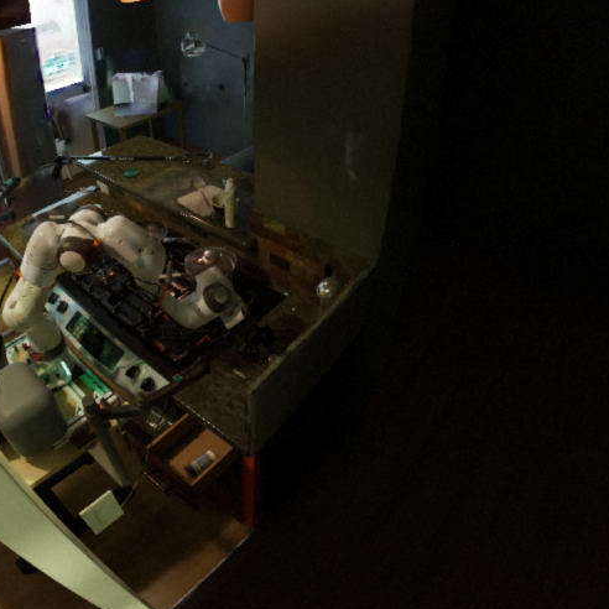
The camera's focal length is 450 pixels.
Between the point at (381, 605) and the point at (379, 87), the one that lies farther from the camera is the point at (381, 605).
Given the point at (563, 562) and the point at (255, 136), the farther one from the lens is the point at (563, 562).
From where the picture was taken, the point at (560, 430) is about 2.4 m away.
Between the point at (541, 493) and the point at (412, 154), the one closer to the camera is the point at (412, 154).
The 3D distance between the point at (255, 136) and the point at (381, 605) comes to 2.0 m.
